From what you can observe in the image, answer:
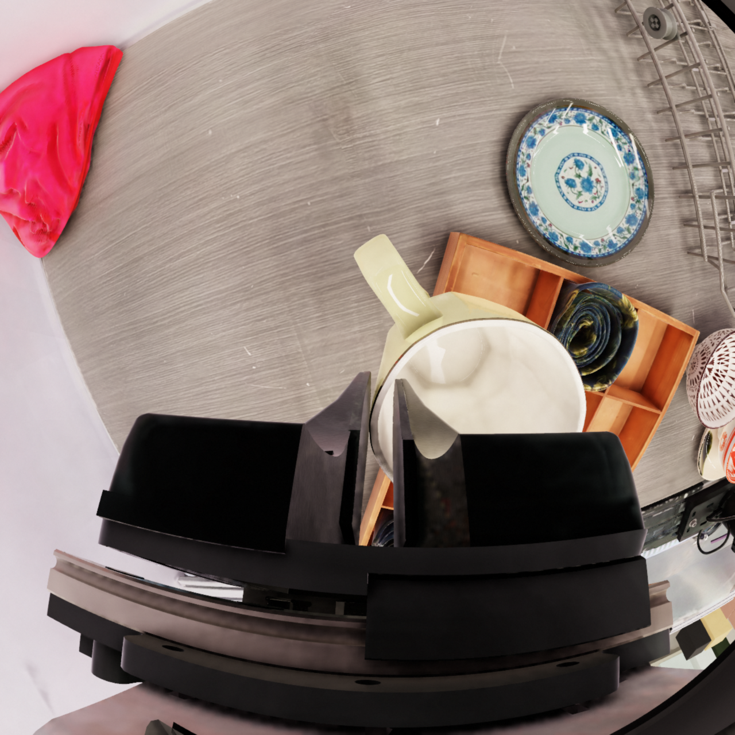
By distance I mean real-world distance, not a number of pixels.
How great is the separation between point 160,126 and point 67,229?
168 mm

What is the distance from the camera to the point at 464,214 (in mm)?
292

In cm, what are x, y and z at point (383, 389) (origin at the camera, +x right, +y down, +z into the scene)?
(0.5, 0.7, 12.8)

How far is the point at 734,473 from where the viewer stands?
313mm

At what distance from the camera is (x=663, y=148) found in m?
0.243

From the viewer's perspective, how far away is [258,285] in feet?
1.072

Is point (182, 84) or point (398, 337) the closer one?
point (398, 337)

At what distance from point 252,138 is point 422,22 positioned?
18.8 cm

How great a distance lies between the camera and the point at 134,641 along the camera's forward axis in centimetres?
2.5

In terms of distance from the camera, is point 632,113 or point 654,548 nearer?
point 632,113

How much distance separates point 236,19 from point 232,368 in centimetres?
35.6

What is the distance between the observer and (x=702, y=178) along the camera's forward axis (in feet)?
0.805

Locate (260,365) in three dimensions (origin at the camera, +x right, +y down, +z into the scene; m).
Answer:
(-0.105, -0.002, 0.356)

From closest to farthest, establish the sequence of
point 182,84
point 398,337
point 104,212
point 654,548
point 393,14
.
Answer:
point 398,337 → point 393,14 → point 182,84 → point 104,212 → point 654,548

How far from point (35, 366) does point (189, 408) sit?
0.246 metres

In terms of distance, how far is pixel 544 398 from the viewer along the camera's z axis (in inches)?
6.29

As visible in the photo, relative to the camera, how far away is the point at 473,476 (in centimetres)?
3.5
